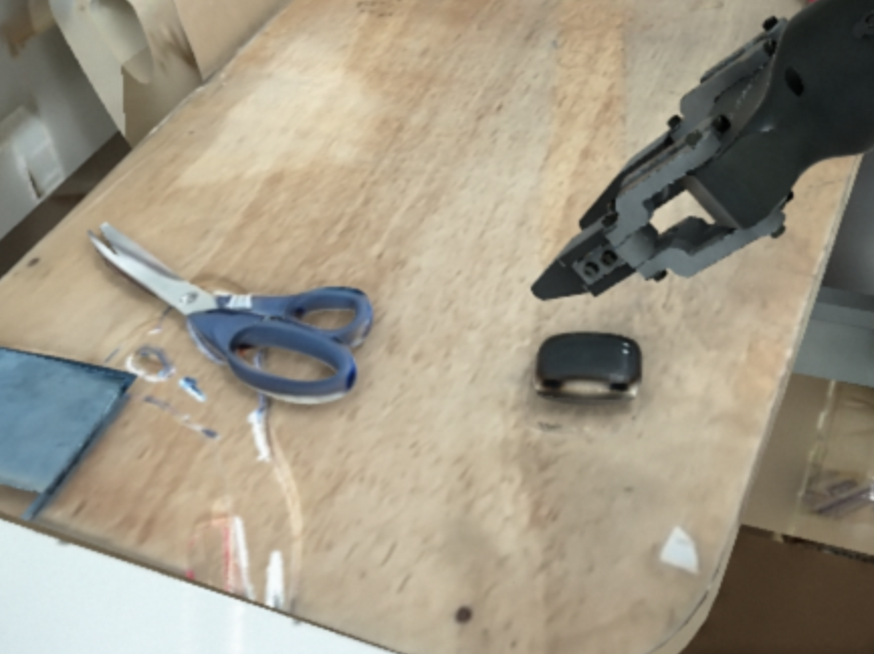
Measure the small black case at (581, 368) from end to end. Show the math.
Physical size ≈ 5.2 cm
Opposite edges: (533, 368), (643, 368)
Apparent size = 643 - 533 = 110 px
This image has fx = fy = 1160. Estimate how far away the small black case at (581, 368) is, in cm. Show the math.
Depth = focal length * physical size / apparent size = 1160 * 5.2 / 110 = 54.8 cm
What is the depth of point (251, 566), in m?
0.52
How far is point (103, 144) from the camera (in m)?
1.01
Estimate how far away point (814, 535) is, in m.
0.90
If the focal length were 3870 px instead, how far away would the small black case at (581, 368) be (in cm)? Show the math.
Depth = focal length * physical size / apparent size = 3870 * 5.2 / 110 = 182.9 cm
